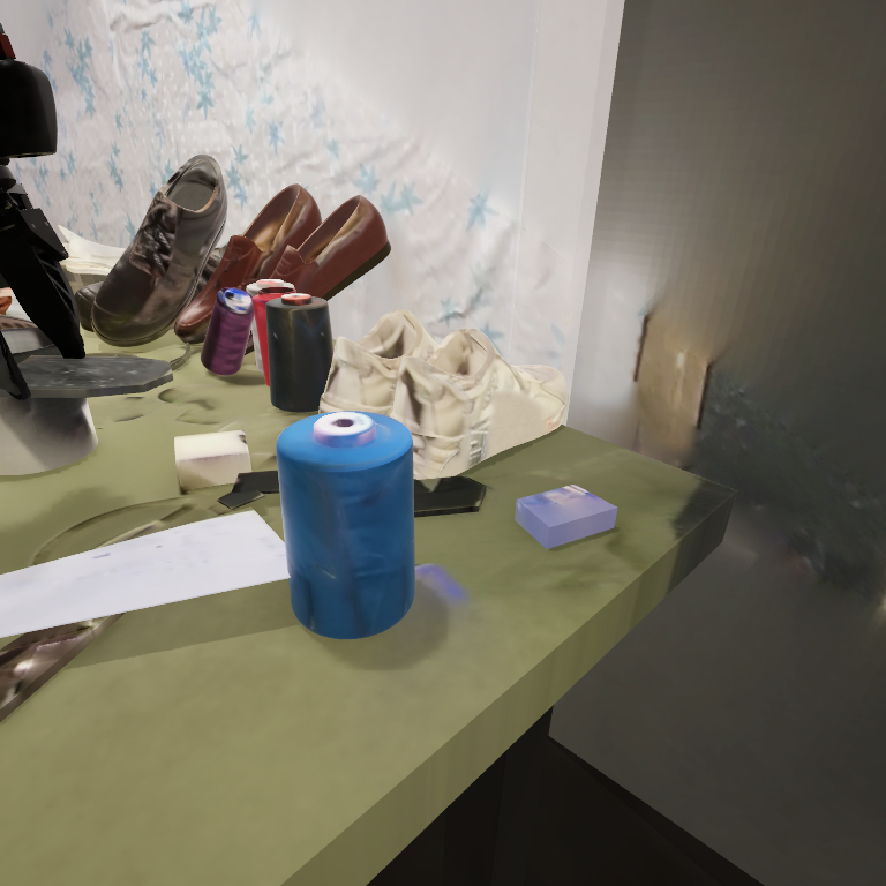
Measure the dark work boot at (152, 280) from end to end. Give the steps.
Real size ≈ 28.1 cm
Endpoints: (114, 345), (220, 168)
Size in pixels = √((220 - 114)² + (345 - 168)²) = 206 px
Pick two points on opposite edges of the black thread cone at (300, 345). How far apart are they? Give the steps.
Real size ≈ 12.0 cm
Endpoints: (297, 293), (304, 412)
Size in pixels = √((304 - 297)² + (412 - 293)²) = 119 px
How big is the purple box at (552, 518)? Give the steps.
Real size ≈ 6.5 cm
Endpoints: (521, 527), (609, 503)
Size in pixels = √((609 - 521)² + (527 - 503)²) = 91 px
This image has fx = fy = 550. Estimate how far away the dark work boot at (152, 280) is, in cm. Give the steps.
Depth = focal length × real size / size in pixels = 550 × 28.1 / 206 = 75.0 cm
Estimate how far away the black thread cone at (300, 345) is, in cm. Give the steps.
Depth = focal length × real size / size in pixels = 550 × 12.0 / 119 = 55.5 cm
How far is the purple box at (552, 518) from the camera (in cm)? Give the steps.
Depth = focal length × real size / size in pixels = 550 × 6.5 / 91 = 39.3 cm
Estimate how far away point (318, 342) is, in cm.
54.5
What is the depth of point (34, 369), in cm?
33.4
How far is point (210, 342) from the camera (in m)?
0.623
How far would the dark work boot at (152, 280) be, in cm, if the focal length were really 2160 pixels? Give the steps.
Depth = focal length × real size / size in pixels = 2160 × 28.1 / 206 = 294.6 cm
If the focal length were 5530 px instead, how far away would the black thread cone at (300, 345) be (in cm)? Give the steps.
Depth = focal length × real size / size in pixels = 5530 × 12.0 / 119 = 557.6 cm
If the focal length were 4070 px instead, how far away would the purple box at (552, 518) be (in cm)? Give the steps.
Depth = focal length × real size / size in pixels = 4070 × 6.5 / 91 = 290.7 cm
